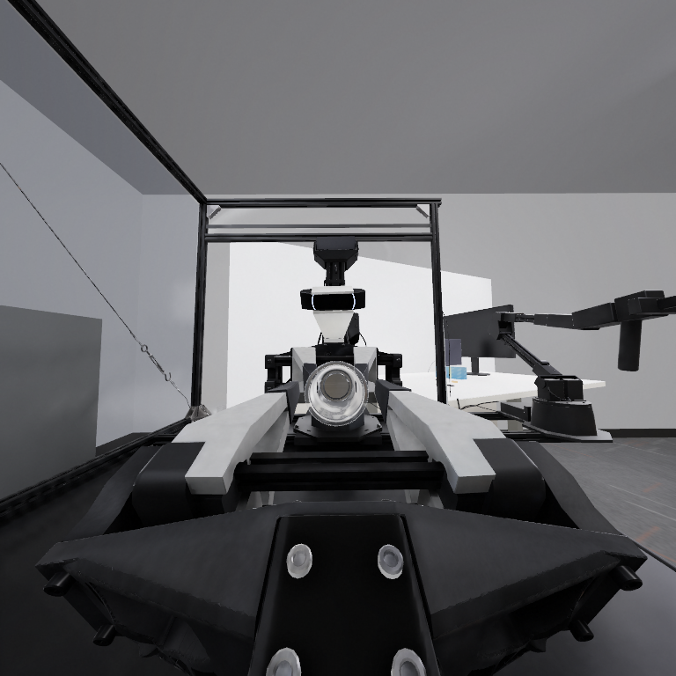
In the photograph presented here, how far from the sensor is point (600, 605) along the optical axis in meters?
0.065

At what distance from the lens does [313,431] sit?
1.643 ft

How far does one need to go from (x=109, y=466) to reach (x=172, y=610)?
1.866 ft

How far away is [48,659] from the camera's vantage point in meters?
0.157

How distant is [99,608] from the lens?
0.212ft

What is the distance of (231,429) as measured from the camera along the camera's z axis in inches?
3.27

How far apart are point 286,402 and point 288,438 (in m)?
0.431

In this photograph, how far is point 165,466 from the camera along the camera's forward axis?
0.230 feet

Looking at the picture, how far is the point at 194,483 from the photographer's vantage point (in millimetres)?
68

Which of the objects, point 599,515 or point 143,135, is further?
point 143,135

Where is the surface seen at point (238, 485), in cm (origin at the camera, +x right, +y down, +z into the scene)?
(-3.5, 5.1, 8.1)

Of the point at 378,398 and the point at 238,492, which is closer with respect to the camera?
the point at 238,492

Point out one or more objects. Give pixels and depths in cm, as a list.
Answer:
- clear plastic cup [325, 406]: 17.9 cm

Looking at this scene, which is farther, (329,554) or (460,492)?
(460,492)

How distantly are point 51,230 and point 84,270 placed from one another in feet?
0.212

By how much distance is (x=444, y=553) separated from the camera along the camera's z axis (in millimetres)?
47

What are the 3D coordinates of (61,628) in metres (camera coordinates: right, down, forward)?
(-0.208, 0.219, 0.175)

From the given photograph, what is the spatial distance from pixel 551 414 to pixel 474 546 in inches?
25.75
